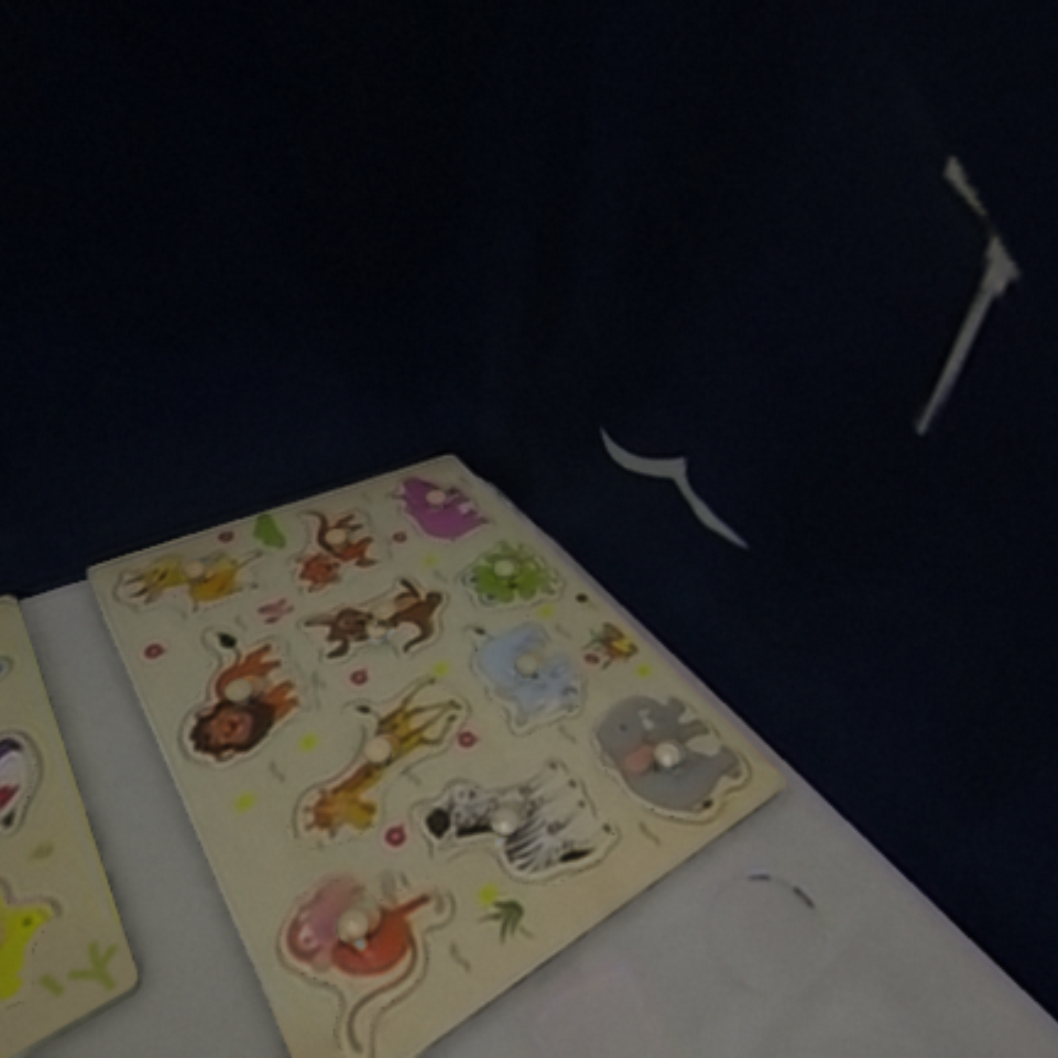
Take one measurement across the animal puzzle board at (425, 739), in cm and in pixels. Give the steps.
True size: about 22.2 cm
Edges: (198, 836), (649, 644)
Size in pixels = sqrt((649 - 198)^2 + (836 - 644)^2) = 490 px
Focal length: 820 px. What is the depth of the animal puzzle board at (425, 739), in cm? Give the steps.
Depth = focal length * true size / size in pixels = 820 * 22.2 / 490 = 37.2 cm
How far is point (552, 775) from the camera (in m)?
0.361
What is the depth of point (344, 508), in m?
0.487
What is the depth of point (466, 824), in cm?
33.9
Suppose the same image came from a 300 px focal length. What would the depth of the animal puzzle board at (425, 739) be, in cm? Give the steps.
Depth = focal length * true size / size in pixels = 300 * 22.2 / 490 = 13.6 cm
